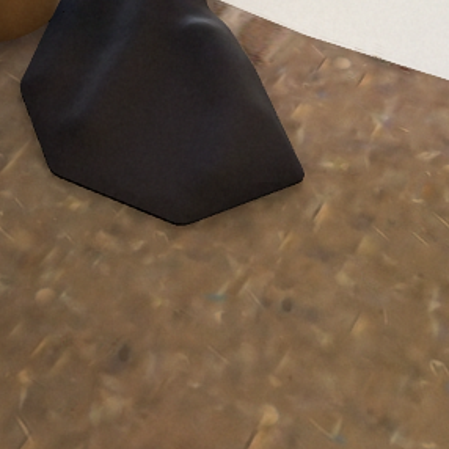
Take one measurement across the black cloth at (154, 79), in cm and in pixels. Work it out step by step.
Real size ≈ 12.6 cm
Endpoints: (33, 124), (242, 48)
Size in the image = √((242 − 33)² + (124 − 48)²) = 222 px
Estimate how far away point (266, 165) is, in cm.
42.8
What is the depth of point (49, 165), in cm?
43.0
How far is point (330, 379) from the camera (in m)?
0.366
